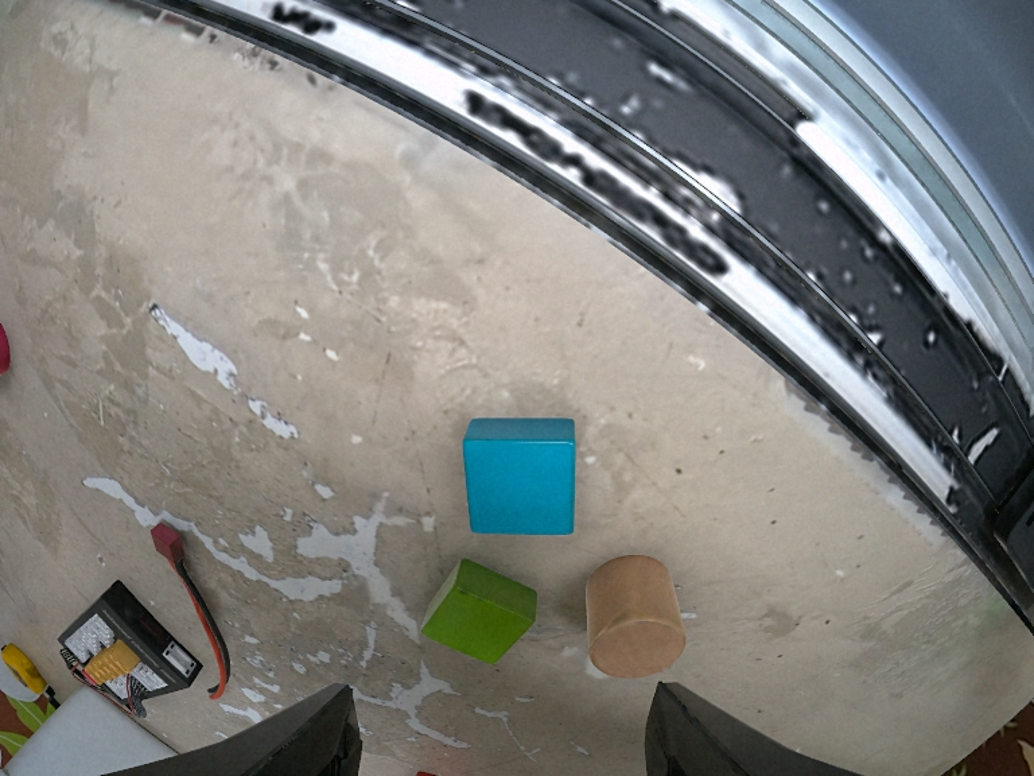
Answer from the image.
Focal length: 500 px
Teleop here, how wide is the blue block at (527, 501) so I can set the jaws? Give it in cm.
2.9 cm
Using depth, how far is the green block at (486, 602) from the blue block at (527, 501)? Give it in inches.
1.6 in
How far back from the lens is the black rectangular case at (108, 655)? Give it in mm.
185 mm
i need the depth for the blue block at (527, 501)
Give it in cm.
13.0 cm
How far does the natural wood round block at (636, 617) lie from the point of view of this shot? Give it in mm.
125 mm
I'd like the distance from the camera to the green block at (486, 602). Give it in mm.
144 mm
